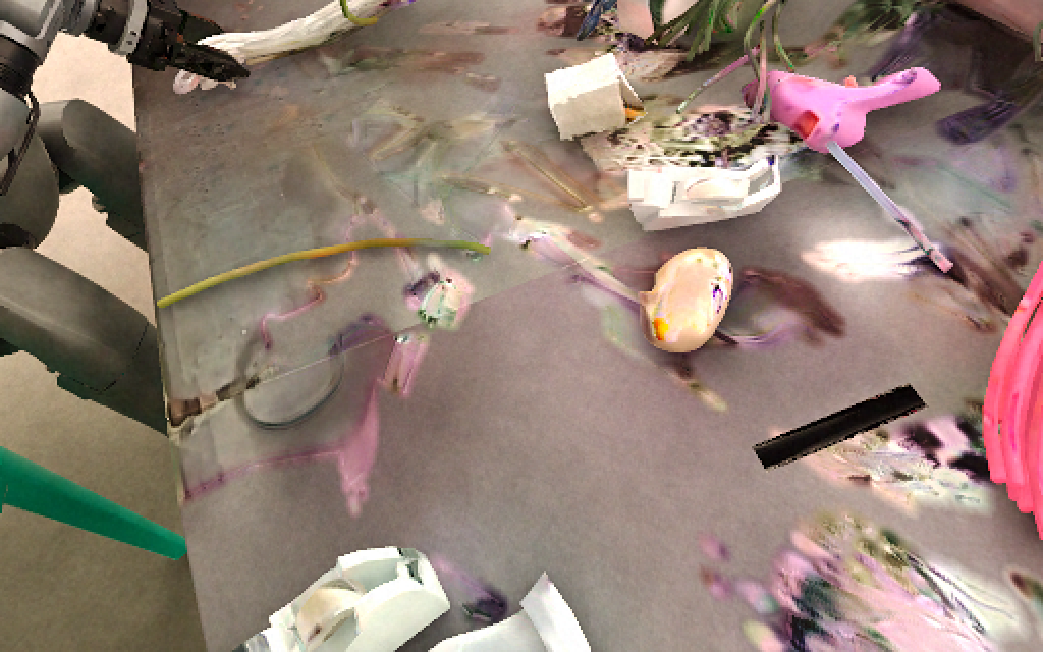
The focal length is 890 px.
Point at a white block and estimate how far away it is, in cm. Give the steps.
Location: (595, 82)
Endpoints: (550, 111), (630, 85)
Apparent size = sqrt((630 - 550)**2 + (111 - 85)**2) = 84 px
True size ~ 6.7 cm
Distance = focal length * true size / apparent size = 890 * 6.7 / 84 = 71.0 cm
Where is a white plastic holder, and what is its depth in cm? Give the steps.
Location: (683, 200)
Endpoints: (627, 201), (779, 186)
Apparent size = sqrt((779 - 627)**2 + (201 - 186)**2) = 153 px
True size ~ 10.8 cm
Distance = focal length * true size / apparent size = 890 * 10.8 / 153 = 62.8 cm
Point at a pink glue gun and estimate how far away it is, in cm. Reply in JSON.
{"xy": [828, 109], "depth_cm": 67.6}
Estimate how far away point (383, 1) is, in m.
0.862
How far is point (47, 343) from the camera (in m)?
0.869
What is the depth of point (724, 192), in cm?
63.5
